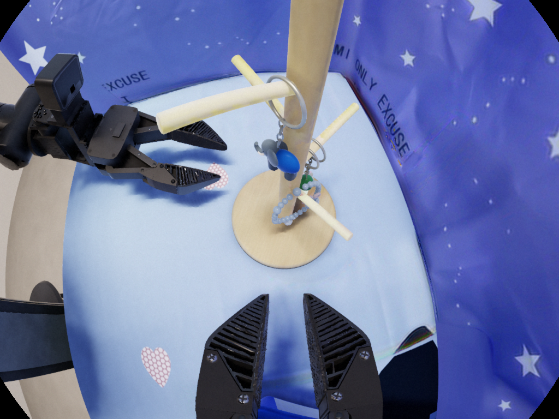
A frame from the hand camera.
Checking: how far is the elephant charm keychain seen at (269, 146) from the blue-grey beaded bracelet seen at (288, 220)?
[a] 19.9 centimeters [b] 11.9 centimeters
[b] 11.9 centimeters

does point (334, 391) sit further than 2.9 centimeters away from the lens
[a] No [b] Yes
[b] Yes

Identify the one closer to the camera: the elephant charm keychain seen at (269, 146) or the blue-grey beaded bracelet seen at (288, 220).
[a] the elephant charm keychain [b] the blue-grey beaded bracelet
[a] the elephant charm keychain

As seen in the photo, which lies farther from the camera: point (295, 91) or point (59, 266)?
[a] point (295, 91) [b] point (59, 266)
[b] point (59, 266)

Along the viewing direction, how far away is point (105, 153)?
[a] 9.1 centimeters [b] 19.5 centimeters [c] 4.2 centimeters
[b] 19.5 centimeters

